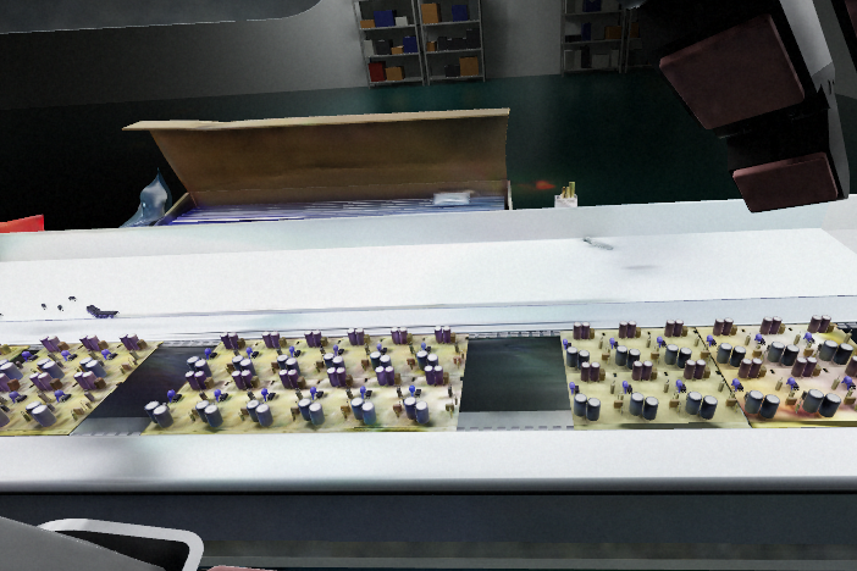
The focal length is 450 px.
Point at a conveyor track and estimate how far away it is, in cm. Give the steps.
Pixel: (514, 492)
Edge pixels: (512, 430), (512, 541)
Size in the image = 541 - 430 = 111 px
Physical size ~ 9.4 cm
Distance from the camera = focal length * physical size / size in the image = 450 * 9.4 / 111 = 38.1 cm
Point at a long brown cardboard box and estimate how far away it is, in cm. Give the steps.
Pixel: (219, 176)
Edge pixels: (174, 172), (505, 161)
Size in the image = sqrt((505 - 174)**2 + (172 - 161)**2) = 331 px
Physical size ~ 61.0 cm
Distance from the camera = focal length * physical size / size in the image = 450 * 61.0 / 331 = 82.9 cm
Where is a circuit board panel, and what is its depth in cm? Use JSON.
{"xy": [387, 375], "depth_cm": 45.7}
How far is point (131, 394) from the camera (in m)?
0.606
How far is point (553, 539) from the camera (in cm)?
38.9
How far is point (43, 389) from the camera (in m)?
0.492
